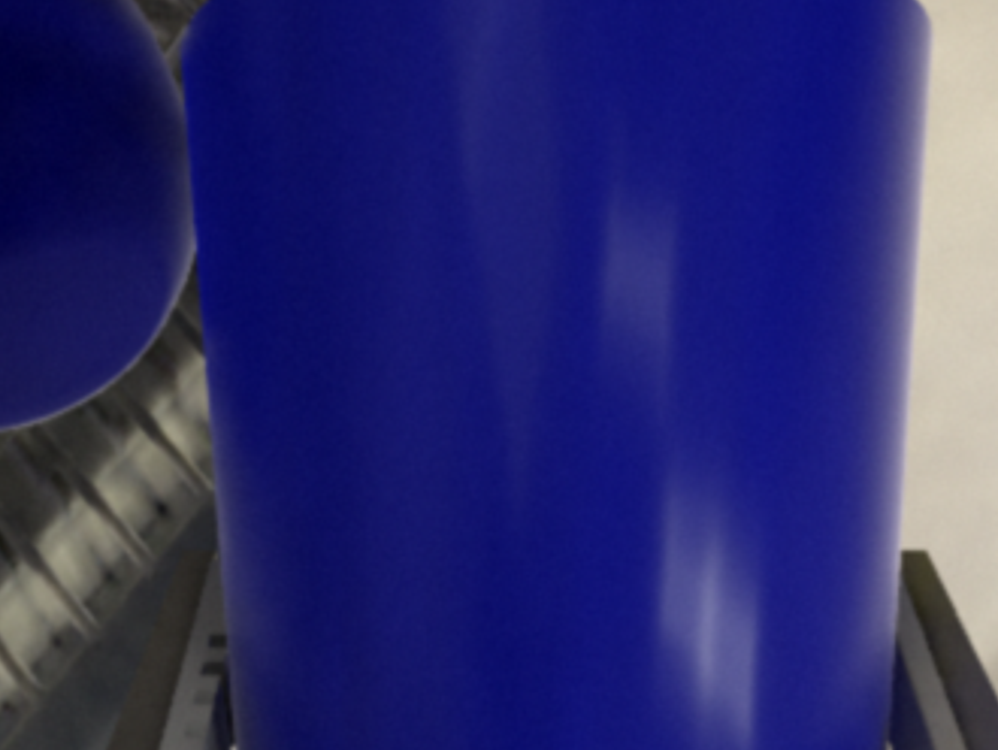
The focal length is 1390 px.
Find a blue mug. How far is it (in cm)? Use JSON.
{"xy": [645, 207], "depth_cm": 11.5}
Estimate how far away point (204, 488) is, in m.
0.34
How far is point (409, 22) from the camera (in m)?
0.12
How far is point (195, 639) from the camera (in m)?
0.14
